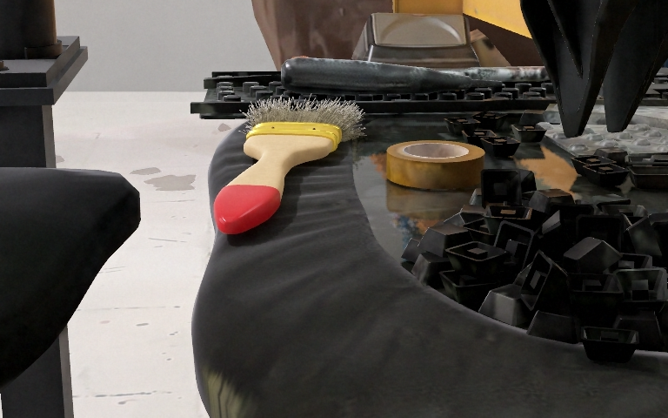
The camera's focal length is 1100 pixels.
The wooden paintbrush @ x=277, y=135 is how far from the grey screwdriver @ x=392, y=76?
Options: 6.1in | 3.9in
6.1in
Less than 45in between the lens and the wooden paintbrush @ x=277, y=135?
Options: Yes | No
Yes
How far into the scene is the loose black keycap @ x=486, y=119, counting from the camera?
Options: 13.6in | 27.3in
27.3in
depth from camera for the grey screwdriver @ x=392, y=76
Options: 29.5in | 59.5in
29.5in
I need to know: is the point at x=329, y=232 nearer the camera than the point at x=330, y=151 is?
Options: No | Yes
Yes
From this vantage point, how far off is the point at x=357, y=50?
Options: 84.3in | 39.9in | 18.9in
84.3in
